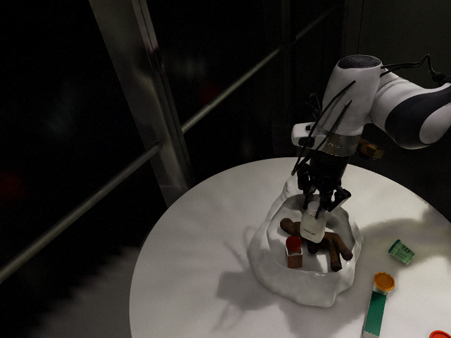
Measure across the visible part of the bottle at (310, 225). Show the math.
True span ≈ 5.9 cm
Opposite edges: (300, 223), (324, 230)
Span in the image = √((324 - 300)² + (230 - 223)²) = 25 px
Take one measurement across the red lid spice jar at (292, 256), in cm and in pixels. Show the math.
True span ≈ 4.9 cm
Opposite edges: (285, 256), (302, 256)
Span in the image = 302 - 285 = 17 px
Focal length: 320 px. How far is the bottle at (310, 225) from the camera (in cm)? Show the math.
Depth = focal length × true span / span in the image = 320 × 5.9 / 25 = 75.5 cm
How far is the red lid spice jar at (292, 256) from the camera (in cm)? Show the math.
Depth = focal length × true span / span in the image = 320 × 4.9 / 17 = 92.2 cm
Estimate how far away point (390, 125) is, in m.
0.554
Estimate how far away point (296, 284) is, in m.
0.858
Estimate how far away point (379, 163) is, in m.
2.299
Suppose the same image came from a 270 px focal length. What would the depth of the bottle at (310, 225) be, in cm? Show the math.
Depth = focal length × true span / span in the image = 270 × 5.9 / 25 = 63.7 cm
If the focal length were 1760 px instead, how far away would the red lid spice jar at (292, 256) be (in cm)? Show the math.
Depth = focal length × true span / span in the image = 1760 × 4.9 / 17 = 507.3 cm
